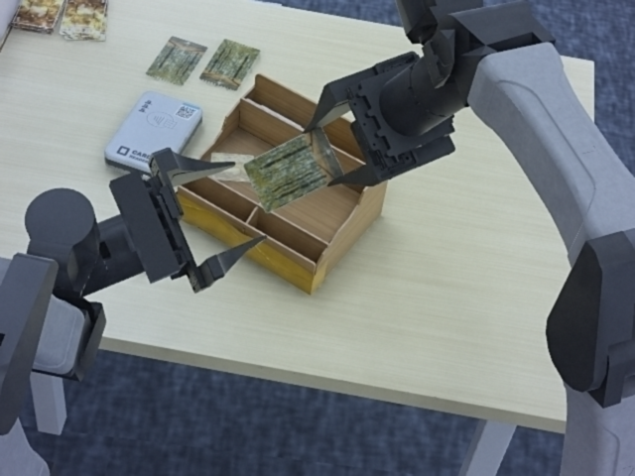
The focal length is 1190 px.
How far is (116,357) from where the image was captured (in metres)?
2.138

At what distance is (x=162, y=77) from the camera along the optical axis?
1.539 m

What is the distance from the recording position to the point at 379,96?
42.12 inches

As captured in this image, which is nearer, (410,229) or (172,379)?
(410,229)

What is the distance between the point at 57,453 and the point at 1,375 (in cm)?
131.2

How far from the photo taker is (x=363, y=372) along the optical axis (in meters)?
1.277

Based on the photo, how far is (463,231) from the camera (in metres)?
1.421

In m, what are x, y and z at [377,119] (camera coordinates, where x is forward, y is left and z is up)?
(1.063, -0.054, 0.106)

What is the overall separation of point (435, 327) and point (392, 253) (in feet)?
0.370

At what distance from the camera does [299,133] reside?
1363mm

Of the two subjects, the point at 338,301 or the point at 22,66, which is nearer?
the point at 338,301

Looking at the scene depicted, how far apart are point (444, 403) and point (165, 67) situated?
1.941 ft

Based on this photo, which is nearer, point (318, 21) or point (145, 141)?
point (145, 141)

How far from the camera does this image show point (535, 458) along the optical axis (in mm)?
2087

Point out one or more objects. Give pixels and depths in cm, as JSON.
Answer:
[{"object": "forest picture card", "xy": [217, 72], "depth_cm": 155.4}]

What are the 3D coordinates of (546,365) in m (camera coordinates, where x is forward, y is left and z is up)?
(1.306, -0.251, -0.140)

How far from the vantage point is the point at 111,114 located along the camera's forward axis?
149.0 centimetres

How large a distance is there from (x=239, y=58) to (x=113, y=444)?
2.562ft
